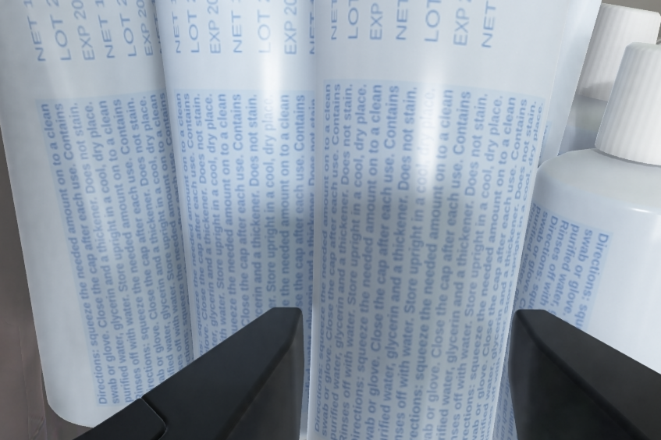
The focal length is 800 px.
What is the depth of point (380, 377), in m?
0.141
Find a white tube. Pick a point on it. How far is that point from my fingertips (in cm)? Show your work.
Where the fingertips would meet: at (406, 344), depth: about 11.1 cm
White tube: at (384, 75), depth: about 13.7 cm
Ahead = object depth - fingertip depth = 13.7 - 11.1 = 2.6 cm
Right of the fingertips: about -0.2 cm
Down from the fingertips: about -4.5 cm
Total distance = sqrt(ahead^2 + right^2 + down^2) = sqrt(2.6^2 + (-0.2)^2 + (-4.5)^2) = 5.2 cm
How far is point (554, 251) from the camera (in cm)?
15.1
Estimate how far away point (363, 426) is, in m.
0.143
